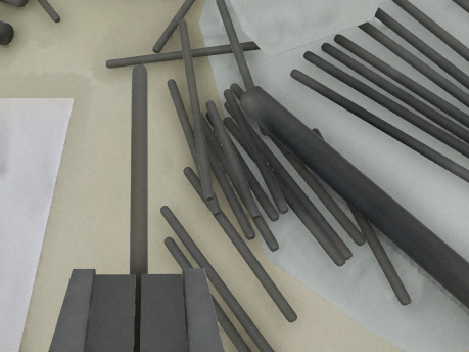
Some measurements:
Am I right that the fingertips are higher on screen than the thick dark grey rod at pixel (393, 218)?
No.

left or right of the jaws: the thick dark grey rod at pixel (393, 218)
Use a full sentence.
Horizontally, the thick dark grey rod at pixel (393, 218) is offset from the gripper to the right.

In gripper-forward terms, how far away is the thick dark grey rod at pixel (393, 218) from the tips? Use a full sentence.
The approach-axis offset between the TCP and the thick dark grey rod at pixel (393, 218) is 83 mm.

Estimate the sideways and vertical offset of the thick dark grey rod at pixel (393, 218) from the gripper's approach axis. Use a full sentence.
The alignment correction needed for the thick dark grey rod at pixel (393, 218) in the tool frame is 80 mm right and 29 mm down.

